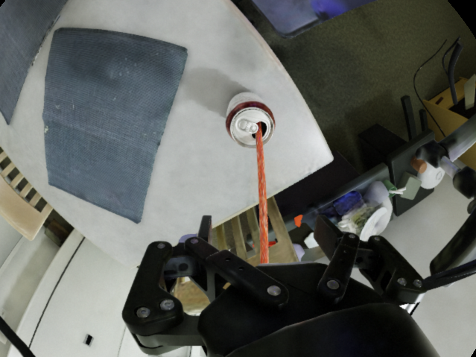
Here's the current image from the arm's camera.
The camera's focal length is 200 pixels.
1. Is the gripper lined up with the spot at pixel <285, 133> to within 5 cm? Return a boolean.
false
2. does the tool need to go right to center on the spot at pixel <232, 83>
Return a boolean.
false
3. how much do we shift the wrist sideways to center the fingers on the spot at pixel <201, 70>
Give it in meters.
left: 0.078 m
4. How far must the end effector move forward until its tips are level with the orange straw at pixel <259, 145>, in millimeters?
88 mm
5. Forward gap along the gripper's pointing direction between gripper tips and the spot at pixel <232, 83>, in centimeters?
20.2 cm
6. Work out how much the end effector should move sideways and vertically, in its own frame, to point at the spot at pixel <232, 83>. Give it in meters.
left: 0.025 m and up: 0.155 m
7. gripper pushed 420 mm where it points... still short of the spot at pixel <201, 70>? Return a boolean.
false
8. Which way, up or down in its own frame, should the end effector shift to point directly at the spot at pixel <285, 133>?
up
